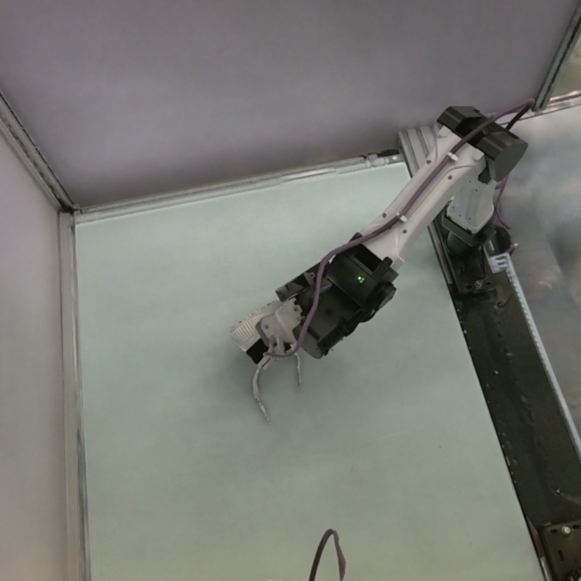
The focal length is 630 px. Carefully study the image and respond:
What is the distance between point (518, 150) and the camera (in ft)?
2.67

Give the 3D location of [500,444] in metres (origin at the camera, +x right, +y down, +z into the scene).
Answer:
(0.359, 0.263, 1.070)

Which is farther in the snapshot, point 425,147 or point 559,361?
point 425,147

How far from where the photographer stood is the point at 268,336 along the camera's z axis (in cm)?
93.5

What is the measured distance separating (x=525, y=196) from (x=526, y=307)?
9.82 inches

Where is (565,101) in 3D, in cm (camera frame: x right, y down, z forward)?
(60.2, -41.5, 137.0)

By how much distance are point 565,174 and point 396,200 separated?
0.67 meters

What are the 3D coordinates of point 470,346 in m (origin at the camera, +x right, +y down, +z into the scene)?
(0.328, 0.101, 1.140)

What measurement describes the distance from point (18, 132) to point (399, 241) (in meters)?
0.73

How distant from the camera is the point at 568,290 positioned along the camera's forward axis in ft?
3.87

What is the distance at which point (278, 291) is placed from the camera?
0.96 metres

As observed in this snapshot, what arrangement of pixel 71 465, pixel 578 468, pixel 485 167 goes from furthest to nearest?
pixel 71 465 > pixel 578 468 > pixel 485 167

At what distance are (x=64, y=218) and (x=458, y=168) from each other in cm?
88.2

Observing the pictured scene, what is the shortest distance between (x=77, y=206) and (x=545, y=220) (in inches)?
38.18

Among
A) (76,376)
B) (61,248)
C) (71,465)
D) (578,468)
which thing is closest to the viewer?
(578,468)

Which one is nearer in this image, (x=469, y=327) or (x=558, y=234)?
(x=469, y=327)

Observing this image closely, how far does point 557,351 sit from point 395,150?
53.7cm

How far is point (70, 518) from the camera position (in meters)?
1.07

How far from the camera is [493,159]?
0.76 metres

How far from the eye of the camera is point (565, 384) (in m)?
1.10

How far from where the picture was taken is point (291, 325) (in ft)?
3.06

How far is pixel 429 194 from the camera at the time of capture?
785 millimetres
